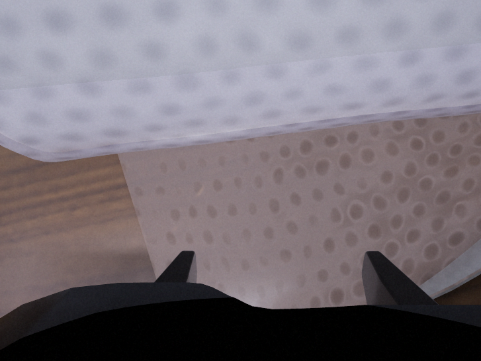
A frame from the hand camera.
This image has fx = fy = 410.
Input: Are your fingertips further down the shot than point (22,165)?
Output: Yes.
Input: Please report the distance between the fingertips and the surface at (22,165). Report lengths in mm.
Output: My estimate: 125mm.
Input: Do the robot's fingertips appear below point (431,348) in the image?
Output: No.
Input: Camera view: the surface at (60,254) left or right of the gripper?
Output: I'm going with left.
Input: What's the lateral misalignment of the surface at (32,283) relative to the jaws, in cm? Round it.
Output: That's 10cm to the left.
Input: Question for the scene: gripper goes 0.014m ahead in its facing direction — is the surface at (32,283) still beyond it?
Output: Yes
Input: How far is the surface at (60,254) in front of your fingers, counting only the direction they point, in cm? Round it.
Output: 4cm or so.
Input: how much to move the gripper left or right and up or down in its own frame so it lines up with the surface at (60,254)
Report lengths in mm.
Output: It's 90mm to the left and 28mm down in the gripper's frame.
